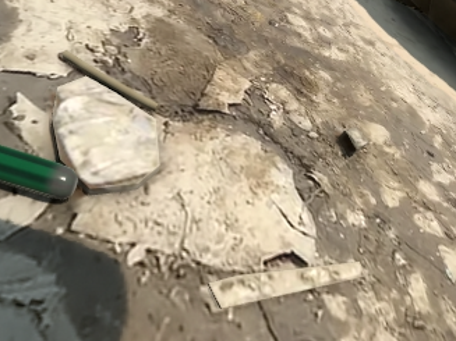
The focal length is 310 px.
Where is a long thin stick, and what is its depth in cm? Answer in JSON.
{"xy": [67, 57], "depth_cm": 26.0}
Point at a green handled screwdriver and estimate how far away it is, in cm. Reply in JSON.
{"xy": [11, 164], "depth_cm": 17.5}
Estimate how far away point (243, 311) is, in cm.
19.4
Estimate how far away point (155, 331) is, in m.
0.172
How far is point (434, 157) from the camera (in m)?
0.365
